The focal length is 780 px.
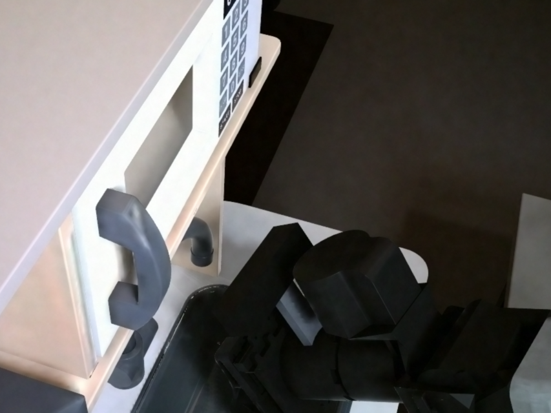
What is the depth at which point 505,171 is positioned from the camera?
1744 millimetres

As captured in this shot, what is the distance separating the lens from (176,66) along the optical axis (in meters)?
0.404

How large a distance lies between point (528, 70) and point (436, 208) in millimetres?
582

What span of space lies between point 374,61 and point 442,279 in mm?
690

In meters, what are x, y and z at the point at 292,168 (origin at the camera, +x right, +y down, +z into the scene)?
(0.036, -0.083, 1.701)

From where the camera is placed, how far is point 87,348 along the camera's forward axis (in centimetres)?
39.1

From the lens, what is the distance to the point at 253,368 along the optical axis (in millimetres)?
567

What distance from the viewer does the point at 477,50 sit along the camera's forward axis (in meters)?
2.052

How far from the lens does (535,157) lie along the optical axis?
178.3cm

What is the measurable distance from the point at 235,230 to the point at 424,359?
1.186ft

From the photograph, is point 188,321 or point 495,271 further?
point 495,271

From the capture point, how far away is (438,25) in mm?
2116

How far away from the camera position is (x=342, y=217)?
5.289 ft

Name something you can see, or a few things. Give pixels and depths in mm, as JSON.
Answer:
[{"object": "tap spout", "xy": [204, 236], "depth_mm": 686}]

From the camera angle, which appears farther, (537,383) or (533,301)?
(533,301)

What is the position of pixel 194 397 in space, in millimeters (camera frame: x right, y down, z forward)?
(-79, 186, 763)

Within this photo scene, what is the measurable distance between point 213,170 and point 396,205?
116.7 centimetres
